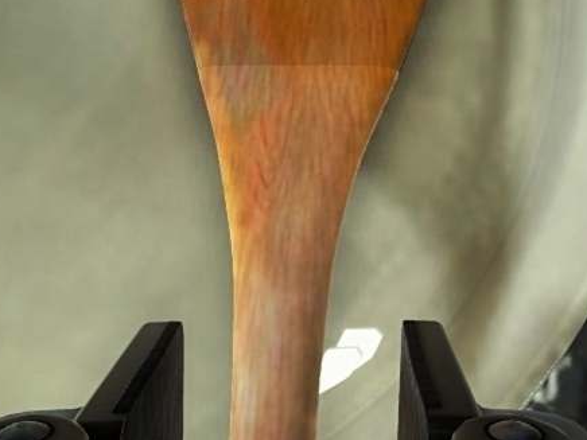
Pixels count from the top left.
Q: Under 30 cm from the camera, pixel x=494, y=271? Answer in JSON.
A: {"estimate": true}
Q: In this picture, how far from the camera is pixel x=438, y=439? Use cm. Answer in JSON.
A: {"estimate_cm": 8.2}
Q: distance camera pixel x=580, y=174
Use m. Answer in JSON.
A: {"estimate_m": 0.161}
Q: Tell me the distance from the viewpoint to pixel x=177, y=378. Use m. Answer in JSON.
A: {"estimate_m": 0.116}
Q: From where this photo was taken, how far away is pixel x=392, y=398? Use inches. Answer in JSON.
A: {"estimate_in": 6.8}
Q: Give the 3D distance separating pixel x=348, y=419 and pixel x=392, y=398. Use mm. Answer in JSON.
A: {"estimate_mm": 12}
